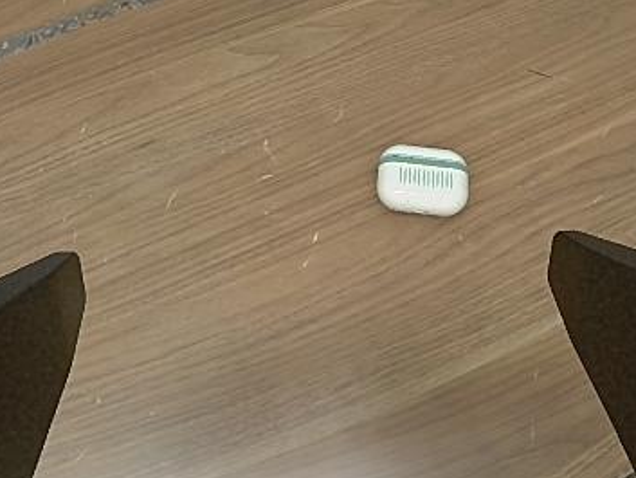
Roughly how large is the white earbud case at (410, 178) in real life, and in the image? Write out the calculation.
Real size ~ 5.9 cm
Opposite edges: (376, 175), (468, 185)
Apparent size = sqrt((468 - 376)**2 + (185 - 175)**2) = 93 px
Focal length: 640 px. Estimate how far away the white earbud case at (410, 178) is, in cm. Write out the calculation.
Distance = focal length * real size / apparent size = 640 * 5.9 / 93 = 40.6 cm
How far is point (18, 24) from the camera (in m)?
0.502
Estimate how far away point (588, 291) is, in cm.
9.4
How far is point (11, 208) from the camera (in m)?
0.423
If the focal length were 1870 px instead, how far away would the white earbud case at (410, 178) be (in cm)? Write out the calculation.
Distance = focal length * real size / apparent size = 1870 * 5.9 / 93 = 118.6 cm
